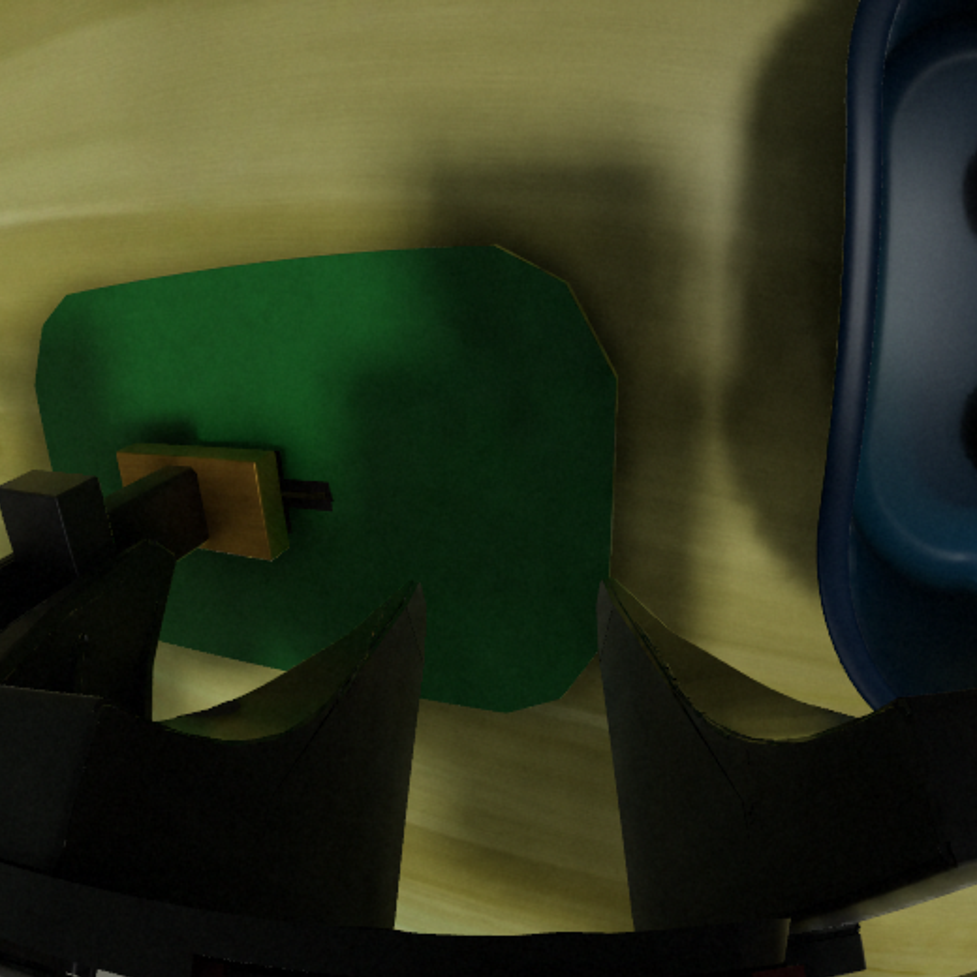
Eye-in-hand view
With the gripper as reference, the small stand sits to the left.
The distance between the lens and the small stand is 17.1 cm.
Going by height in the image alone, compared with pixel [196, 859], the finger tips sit higher.
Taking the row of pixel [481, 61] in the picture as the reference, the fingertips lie below it.
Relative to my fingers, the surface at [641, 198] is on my right.
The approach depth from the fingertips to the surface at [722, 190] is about 6.0 cm.
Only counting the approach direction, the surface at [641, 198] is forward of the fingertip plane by 6.3 cm.
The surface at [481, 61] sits 12.0 cm from the gripper's fingertips.
